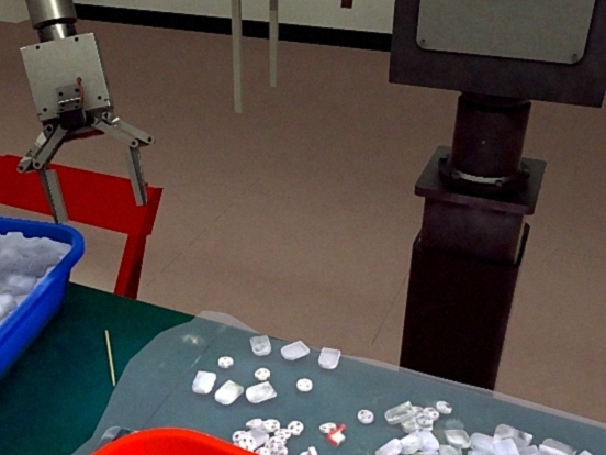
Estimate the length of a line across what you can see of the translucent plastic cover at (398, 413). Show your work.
True size: about 3.1 cm
Edges: (386, 419), (412, 408)
Apparent size = sqrt((412 - 386)^2 + (419 - 408)^2) = 28 px
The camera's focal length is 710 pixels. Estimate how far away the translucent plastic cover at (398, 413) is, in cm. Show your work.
Distance = focal length * true size / apparent size = 710 * 3.1 / 28 = 78.6 cm
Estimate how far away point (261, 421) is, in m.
0.78
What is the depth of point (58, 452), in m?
0.76
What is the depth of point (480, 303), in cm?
109.4
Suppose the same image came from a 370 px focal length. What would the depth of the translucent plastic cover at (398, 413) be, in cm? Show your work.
Distance = focal length * true size / apparent size = 370 * 3.1 / 28 = 41.0 cm
